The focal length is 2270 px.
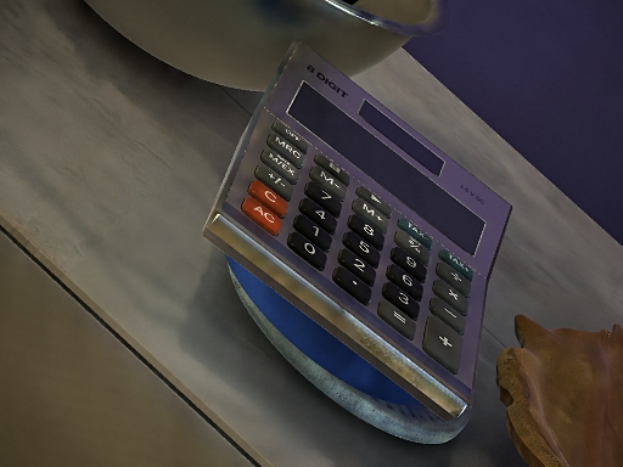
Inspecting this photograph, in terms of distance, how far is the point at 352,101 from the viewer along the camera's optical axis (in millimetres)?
802

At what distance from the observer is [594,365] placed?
2.665 ft

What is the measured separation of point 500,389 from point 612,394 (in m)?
0.105

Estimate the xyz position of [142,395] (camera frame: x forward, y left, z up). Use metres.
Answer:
(0.694, 0.052, -0.050)

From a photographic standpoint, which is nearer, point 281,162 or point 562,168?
point 281,162

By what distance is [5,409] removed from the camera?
709 millimetres

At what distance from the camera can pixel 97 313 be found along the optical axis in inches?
27.22

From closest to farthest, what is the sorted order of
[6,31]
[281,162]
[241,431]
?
[241,431]
[281,162]
[6,31]

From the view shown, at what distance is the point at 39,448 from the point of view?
0.708 meters

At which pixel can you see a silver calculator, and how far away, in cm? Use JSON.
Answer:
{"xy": [318, 225], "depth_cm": 72.3}

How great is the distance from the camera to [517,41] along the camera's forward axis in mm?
1103

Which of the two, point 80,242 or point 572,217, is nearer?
point 80,242

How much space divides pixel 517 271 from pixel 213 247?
22.5 cm

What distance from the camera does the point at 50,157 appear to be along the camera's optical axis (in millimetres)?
748

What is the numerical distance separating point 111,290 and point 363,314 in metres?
0.079

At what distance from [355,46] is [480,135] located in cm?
24.6

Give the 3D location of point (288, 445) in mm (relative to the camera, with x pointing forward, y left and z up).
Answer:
(703, 7, -66)

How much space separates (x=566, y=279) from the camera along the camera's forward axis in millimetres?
1003
